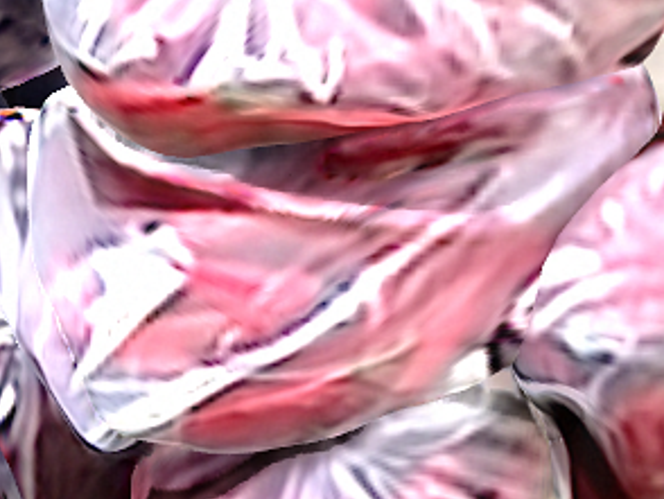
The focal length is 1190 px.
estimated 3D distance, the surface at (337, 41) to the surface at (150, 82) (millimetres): 83
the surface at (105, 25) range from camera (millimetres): 526
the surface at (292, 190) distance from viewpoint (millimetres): 553
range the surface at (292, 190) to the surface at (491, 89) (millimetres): 99
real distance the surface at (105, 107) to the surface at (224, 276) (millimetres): 96
